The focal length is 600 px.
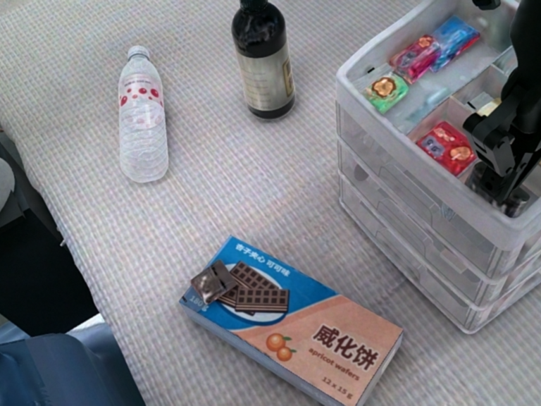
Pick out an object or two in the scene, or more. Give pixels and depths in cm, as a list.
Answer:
- small brown packet (208, 278): 63.0 cm
- clear plastic water bottle (137, 137): 73.9 cm
- blue sachet (446, 37): 57.0 cm
- dark bottle (267, 77): 73.1 cm

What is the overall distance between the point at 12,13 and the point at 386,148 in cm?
77.1

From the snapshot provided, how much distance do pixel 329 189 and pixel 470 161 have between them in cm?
25.6

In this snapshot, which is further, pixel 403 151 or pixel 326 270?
pixel 326 270

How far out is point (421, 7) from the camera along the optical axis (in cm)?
54.6

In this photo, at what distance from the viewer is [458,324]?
622 mm

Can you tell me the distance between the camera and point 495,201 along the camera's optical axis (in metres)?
0.459

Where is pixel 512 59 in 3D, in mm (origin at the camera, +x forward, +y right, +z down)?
(529, 209, -124)

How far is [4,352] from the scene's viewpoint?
0.822 metres

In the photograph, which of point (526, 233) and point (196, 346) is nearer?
point (526, 233)

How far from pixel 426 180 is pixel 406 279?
0.191 m

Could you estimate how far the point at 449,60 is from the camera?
22.14 inches

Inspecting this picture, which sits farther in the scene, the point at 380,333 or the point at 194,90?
the point at 194,90

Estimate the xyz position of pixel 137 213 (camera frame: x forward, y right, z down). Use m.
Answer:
(0.752, -0.170, 0.013)

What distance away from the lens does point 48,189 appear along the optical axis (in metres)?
0.791

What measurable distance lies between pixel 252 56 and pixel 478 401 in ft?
1.449

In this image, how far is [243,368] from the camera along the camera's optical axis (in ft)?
2.070

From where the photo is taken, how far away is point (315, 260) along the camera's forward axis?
2.257 ft
